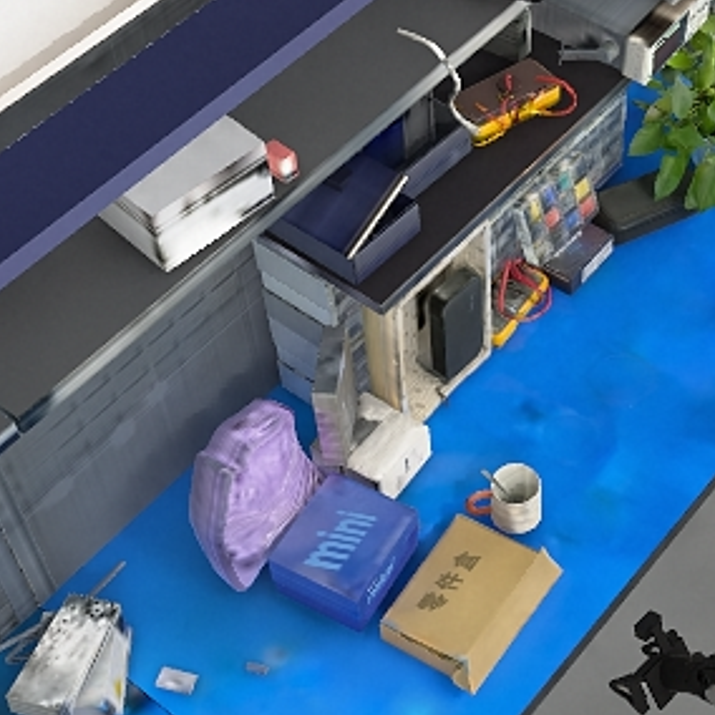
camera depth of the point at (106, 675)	7.5 feet.
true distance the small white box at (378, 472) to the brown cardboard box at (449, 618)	0.9 feet.
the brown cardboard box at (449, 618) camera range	7.6 feet.
